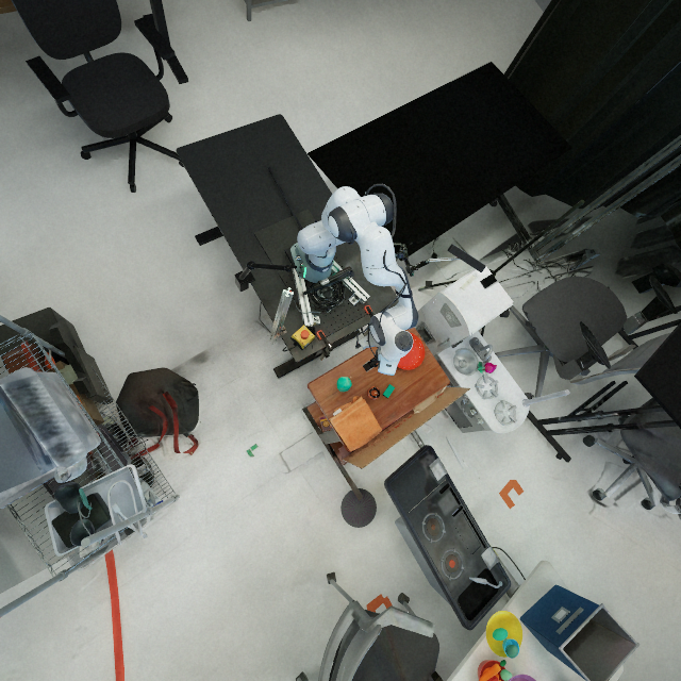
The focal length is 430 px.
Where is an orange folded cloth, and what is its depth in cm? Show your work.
Position in the image: (361, 427)
Opposite edges: (343, 404), (368, 442)
Size in pixels = sqrt((368 - 343)^2 + (442 - 404)^2) = 45 px
Actual size: about 19.3 cm
Depth = focal length * actual size / size in pixels = 430 * 19.3 / 45 = 184.4 cm
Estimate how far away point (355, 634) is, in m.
1.831
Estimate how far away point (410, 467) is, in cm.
229.0
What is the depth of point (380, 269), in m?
1.340
